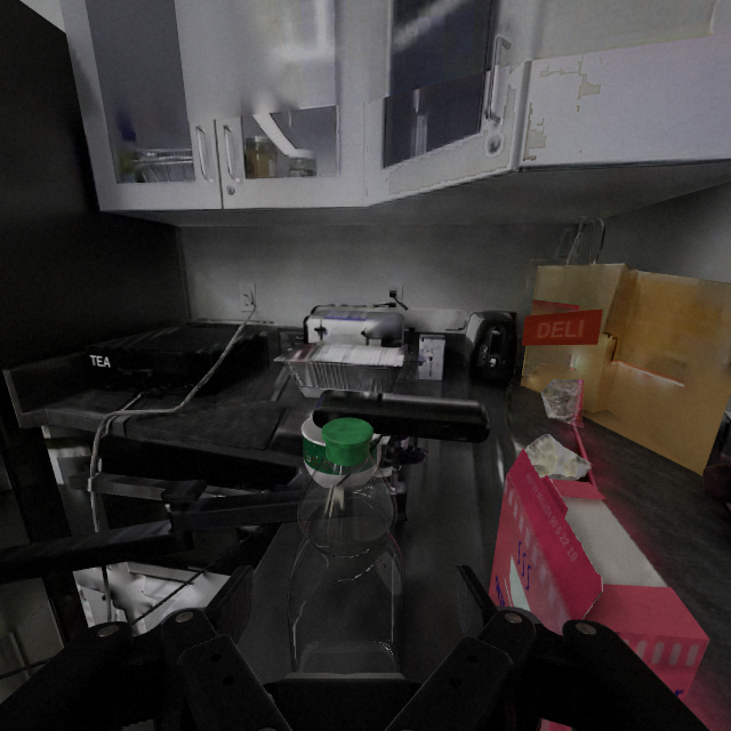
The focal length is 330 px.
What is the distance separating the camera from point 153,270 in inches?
44.79

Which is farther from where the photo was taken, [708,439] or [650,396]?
[650,396]

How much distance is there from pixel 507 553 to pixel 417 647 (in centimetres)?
12.1

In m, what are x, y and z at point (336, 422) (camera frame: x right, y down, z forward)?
(-0.018, 0.034, 0.201)

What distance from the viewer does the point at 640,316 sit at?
0.703 metres

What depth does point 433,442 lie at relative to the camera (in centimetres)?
63.7

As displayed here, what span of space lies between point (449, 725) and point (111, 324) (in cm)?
120.6

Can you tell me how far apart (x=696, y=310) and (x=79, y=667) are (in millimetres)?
817

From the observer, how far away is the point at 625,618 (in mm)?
164

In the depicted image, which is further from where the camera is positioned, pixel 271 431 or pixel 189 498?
pixel 271 431

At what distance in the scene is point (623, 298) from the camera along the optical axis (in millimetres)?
716

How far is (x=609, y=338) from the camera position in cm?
73.4

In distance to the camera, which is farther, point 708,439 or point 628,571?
point 708,439

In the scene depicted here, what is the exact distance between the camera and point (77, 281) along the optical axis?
0.867 meters

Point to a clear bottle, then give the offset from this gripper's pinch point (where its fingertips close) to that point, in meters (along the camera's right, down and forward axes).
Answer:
[328, 577], offset (-0.017, 0.028, 0.042)

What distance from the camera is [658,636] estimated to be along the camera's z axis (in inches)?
6.17

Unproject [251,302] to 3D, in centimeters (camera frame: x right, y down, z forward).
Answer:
(-43.6, -24.3, 127.5)

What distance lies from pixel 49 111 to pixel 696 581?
56.82 inches
